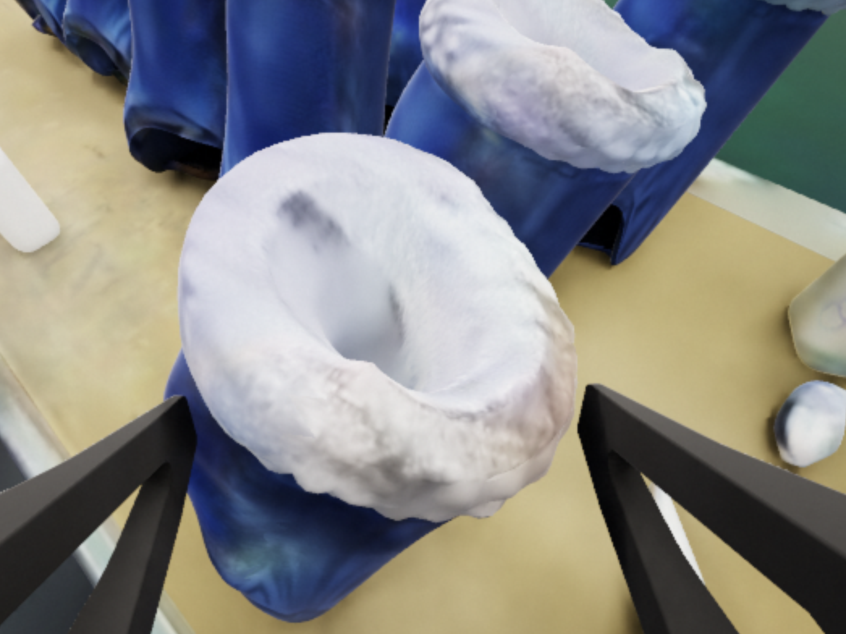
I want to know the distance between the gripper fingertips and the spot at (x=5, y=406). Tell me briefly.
approx 24.3 cm

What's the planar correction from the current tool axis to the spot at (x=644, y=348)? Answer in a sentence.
Move the gripper 14.1 cm to the right and 7.3 cm down.

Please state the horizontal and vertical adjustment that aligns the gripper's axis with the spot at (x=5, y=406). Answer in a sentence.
Move the gripper 19.1 cm to the left and 9.9 cm down.

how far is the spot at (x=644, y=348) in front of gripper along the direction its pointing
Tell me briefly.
Around 13.1 cm forward.

